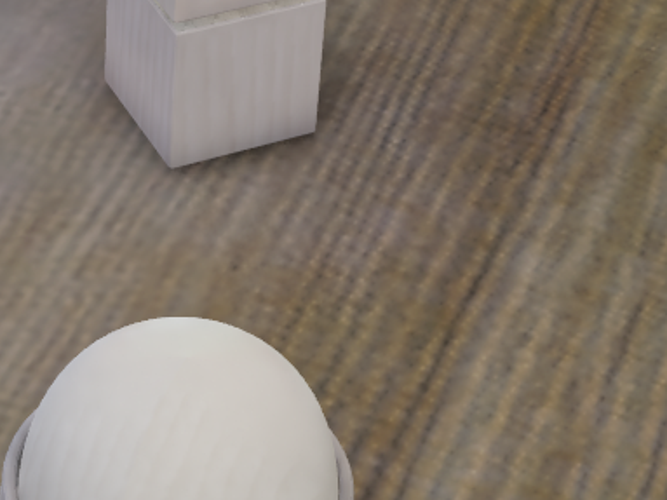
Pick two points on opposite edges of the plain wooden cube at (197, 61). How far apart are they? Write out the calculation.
True span ≈ 4.1 cm
Edges: (106, 54), (320, 72)
Apparent span = √((320 - 106)² + (72 - 54)²) = 215 px
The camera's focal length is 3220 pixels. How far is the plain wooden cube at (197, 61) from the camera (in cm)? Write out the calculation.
Distance = focal length × true span / apparent span = 3220 × 4.1 / 215 = 61.4 cm
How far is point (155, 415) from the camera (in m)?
0.415
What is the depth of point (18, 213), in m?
0.570
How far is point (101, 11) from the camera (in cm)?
61.9
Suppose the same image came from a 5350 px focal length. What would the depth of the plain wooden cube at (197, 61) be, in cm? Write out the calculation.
Distance = focal length × true span / apparent span = 5350 × 4.1 / 215 = 102.0 cm
